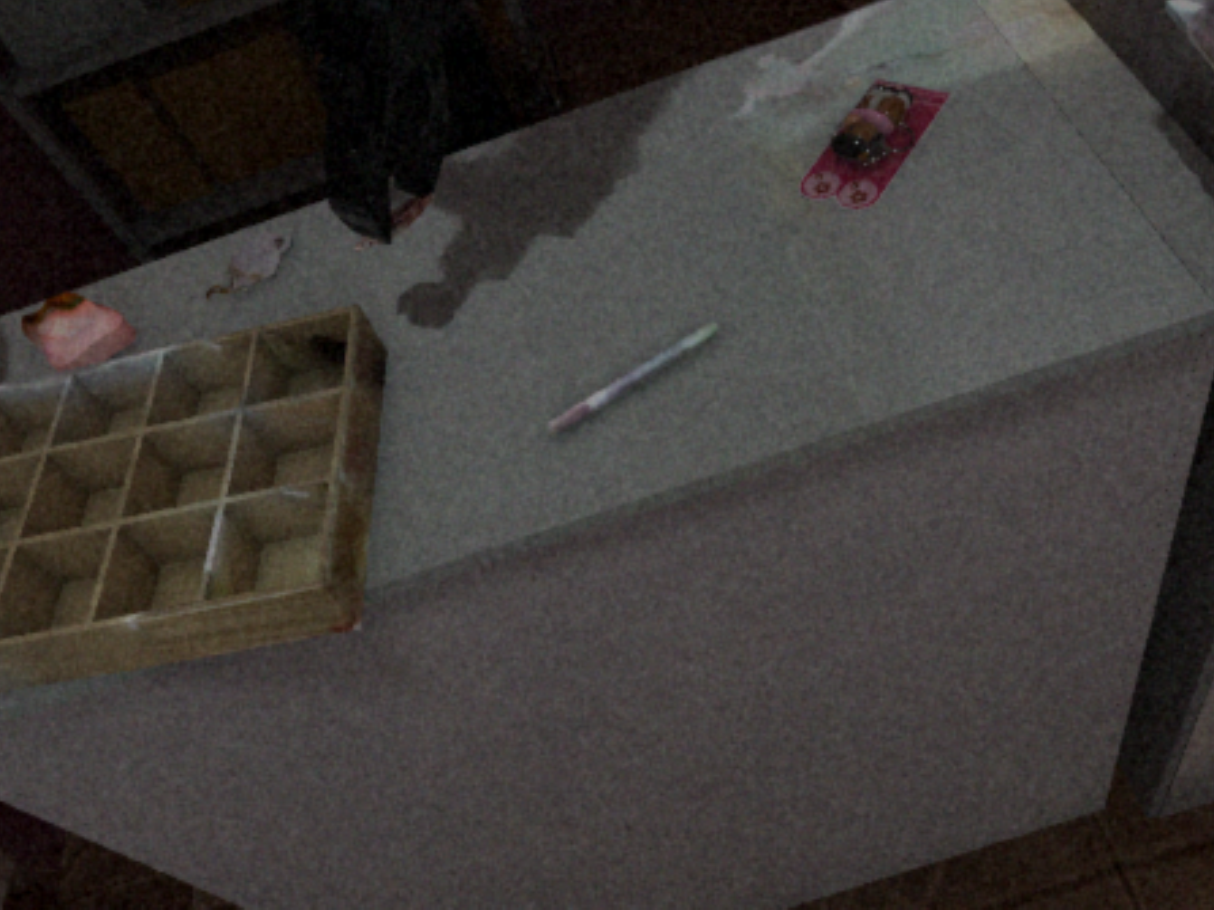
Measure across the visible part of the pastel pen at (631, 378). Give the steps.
Actual size ≈ 12.4 cm
Edges: (551, 429), (716, 325)
Apparent size = √((716 − 551)² + (429 − 325)²) = 195 px
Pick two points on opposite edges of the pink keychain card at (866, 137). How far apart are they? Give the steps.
Actual size ≈ 5.3 cm
Edges: (841, 120), (904, 164)
Apparent size = √((904 − 841)² + (164 − 120)²) = 77 px
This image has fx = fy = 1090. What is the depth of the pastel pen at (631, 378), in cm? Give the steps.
Depth = focal length × actual size / apparent size = 1090 × 12.4 / 195 = 69.3 cm
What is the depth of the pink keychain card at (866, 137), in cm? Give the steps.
Depth = focal length × actual size / apparent size = 1090 × 5.3 / 77 = 75.0 cm
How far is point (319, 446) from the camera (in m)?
0.73
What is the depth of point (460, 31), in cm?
116.1
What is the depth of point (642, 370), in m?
0.69
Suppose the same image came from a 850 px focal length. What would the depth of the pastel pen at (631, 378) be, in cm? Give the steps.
Depth = focal length × actual size / apparent size = 850 × 12.4 / 195 = 54.1 cm
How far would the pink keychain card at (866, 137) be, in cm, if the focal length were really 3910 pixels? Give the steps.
Depth = focal length × actual size / apparent size = 3910 × 5.3 / 77 = 269.1 cm
